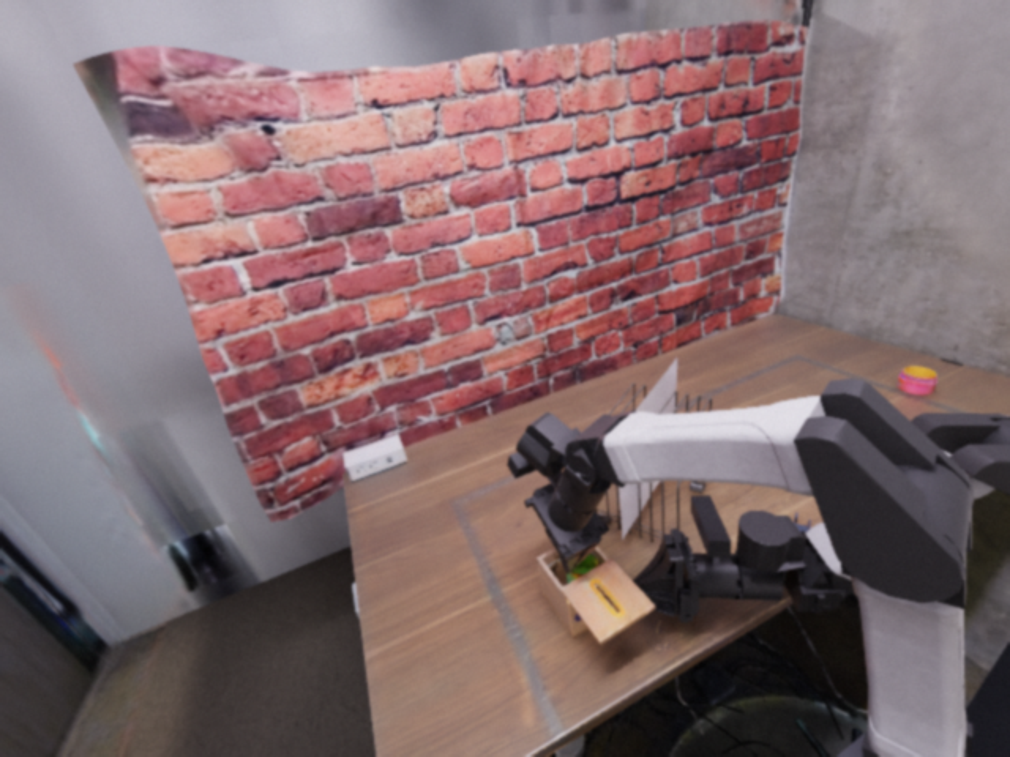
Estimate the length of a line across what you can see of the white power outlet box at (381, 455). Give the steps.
Real span ≈ 13.8 cm
Endpoints: (345, 468), (403, 448)
Span in the image = √((403 - 345)² + (468 - 448)²) = 61 px
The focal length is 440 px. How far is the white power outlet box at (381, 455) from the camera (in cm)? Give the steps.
Distance = focal length × real span / span in the image = 440 × 13.8 / 61 = 99.5 cm
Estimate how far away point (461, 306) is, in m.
1.06
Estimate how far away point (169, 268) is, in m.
1.37
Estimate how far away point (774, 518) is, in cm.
55.3
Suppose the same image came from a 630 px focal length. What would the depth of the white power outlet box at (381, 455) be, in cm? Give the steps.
Distance = focal length × real span / span in the image = 630 × 13.8 / 61 = 142.5 cm
